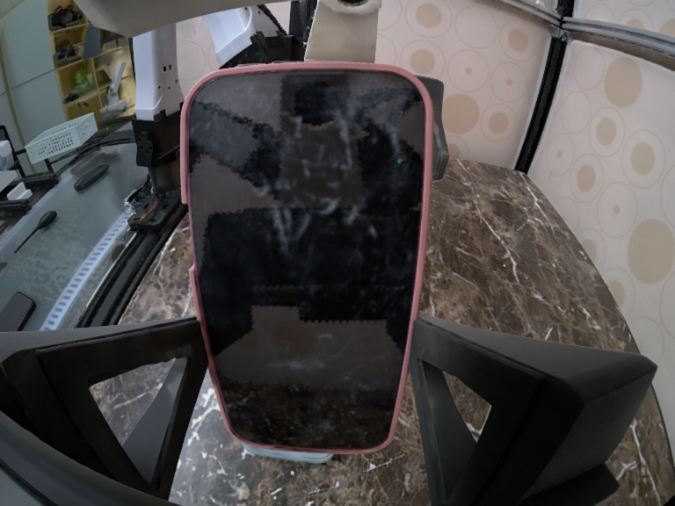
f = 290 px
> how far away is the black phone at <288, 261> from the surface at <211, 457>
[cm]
Around 21 centimetres.
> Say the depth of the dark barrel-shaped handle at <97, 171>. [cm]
Around 48 centimetres.
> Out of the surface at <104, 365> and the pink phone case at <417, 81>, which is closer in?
The surface at <104, 365>.
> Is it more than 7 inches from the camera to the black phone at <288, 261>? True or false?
False.
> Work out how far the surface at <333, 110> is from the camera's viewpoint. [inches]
Around 3 inches.
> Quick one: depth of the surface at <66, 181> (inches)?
Around 20 inches.
